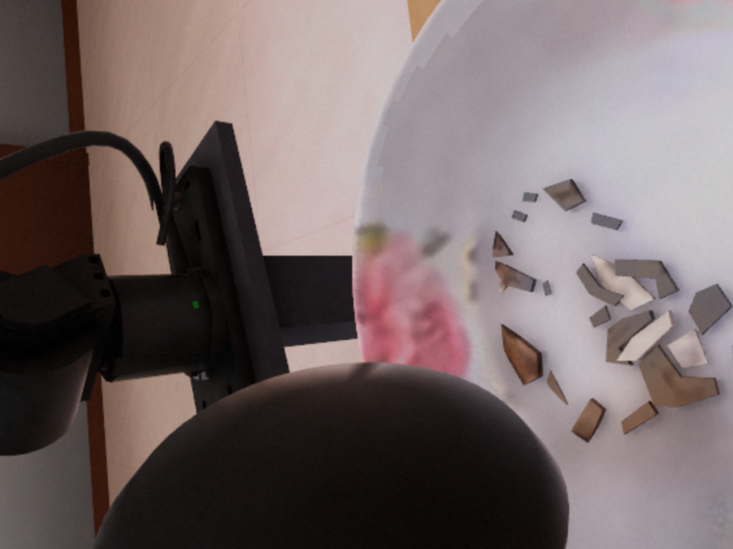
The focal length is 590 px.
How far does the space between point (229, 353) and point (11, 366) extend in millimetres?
115

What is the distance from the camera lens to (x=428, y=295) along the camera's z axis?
0.218m

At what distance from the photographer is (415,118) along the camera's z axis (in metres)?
0.206

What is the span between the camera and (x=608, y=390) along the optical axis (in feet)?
0.588

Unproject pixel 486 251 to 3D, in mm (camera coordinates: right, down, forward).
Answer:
(43, -8, 210)

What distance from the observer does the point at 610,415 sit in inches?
7.03

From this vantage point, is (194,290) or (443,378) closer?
(443,378)

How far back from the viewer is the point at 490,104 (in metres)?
0.196

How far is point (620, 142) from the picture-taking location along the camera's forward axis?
0.174 metres

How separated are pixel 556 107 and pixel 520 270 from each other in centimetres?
5.5

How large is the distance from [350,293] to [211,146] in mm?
137

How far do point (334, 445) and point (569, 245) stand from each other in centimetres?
14.6

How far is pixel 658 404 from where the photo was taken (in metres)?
0.165

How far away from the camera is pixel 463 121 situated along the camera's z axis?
202mm

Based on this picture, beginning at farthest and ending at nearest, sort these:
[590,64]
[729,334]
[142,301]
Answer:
[142,301], [590,64], [729,334]

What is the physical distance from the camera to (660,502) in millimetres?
160

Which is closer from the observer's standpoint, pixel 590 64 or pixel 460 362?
pixel 590 64

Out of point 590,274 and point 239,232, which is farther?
point 239,232

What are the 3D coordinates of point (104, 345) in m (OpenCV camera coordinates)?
(-0.147, 0.040, 0.337)

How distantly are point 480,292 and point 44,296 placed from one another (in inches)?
8.24

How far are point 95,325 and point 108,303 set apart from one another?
0.013m

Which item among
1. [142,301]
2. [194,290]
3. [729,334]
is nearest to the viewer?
[729,334]

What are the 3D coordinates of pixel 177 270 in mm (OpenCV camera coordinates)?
(-121, -2, 382)
